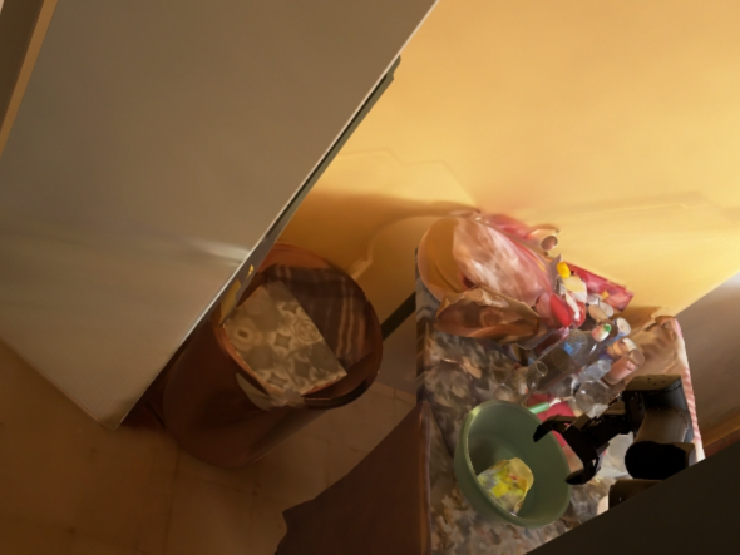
Looking at this photo, what's the depth of the large bag at [442, 248]?
A) 2.16 meters B) 3.67 meters
Answer: A
Estimate the camera's range to pixel [478, 508].
A) 1.15 meters B) 1.90 meters
Answer: B
Depth to the bottle at [567, 351], please.
A) 3.95 meters B) 2.11 meters
Answer: B
What is the depth value of the brown bag at [460, 310]?
A) 4.47 meters B) 2.17 meters
Answer: B
Depth reading at pixel [652, 335]?
A) 1.33 meters B) 0.69 meters C) 2.55 meters
Answer: C
